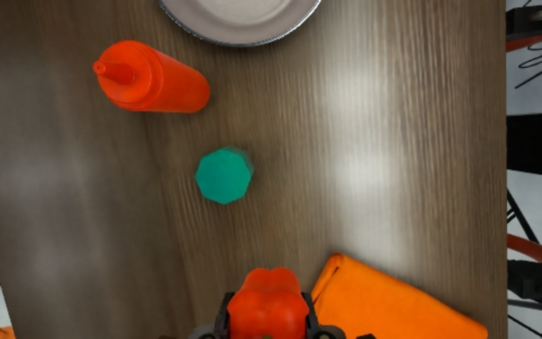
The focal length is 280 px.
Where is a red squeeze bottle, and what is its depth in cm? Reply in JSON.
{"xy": [121, 69], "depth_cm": 12.9}
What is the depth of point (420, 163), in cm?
24.0
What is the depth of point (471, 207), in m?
0.245
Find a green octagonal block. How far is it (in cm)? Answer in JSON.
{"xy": [222, 181], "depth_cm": 20.0}
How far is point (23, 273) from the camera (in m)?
0.253
